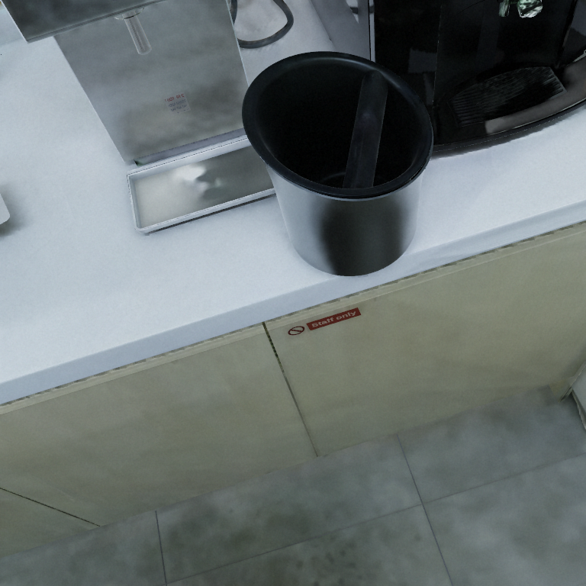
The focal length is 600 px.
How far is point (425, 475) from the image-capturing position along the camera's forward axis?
136.5cm

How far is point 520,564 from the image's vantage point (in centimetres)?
125.2

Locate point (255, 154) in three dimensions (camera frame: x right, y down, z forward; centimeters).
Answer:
(-4.7, -17.1, 74.5)

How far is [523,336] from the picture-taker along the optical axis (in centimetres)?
100.1

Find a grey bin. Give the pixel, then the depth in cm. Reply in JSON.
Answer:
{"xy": [371, 223], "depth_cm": 56.8}

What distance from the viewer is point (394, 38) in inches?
24.41

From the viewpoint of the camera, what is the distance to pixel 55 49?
0.928 metres

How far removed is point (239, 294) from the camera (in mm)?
663

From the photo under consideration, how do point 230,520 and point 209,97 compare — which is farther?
point 230,520

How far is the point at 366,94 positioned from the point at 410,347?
44.2 centimetres

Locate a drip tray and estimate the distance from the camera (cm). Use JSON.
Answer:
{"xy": [183, 180], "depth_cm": 74.1}

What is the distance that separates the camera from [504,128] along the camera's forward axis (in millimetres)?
669

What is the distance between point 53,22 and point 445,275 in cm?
50.4

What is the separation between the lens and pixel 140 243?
28.27 inches

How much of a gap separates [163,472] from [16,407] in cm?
40.1

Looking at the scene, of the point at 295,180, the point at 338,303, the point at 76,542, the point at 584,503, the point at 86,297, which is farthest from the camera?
the point at 76,542

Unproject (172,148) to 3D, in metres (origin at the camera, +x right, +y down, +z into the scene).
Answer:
(-0.154, -0.184, 0.768)

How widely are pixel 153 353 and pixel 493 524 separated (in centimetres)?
94.8

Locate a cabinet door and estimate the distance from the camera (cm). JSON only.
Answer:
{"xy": [18, 513], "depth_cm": 105.2}

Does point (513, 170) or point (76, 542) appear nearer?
point (513, 170)
